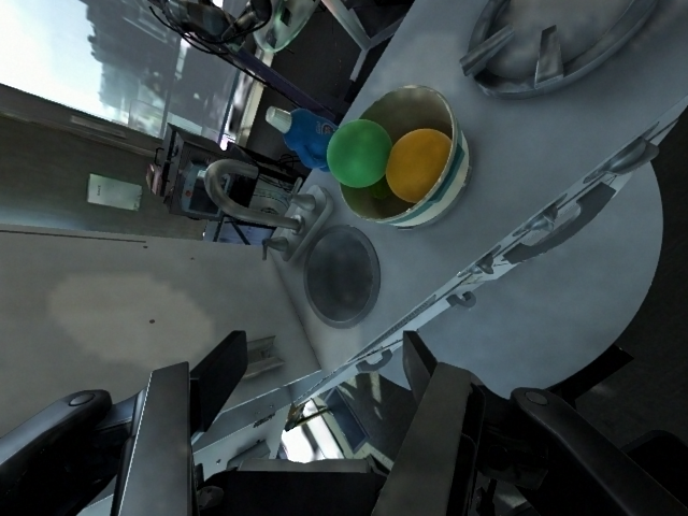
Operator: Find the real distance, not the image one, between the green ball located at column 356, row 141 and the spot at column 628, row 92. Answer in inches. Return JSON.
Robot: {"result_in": 8.3}
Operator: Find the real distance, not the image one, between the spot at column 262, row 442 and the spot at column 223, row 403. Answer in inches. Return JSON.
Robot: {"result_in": 23.6}
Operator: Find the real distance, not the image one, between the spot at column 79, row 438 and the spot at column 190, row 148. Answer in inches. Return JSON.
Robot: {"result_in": 64.9}
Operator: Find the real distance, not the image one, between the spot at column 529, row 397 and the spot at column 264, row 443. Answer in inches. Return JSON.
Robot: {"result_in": 26.1}
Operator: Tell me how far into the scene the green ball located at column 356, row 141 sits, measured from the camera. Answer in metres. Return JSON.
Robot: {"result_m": 0.198}
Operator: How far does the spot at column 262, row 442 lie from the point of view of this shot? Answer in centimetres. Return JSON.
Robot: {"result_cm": 54.2}
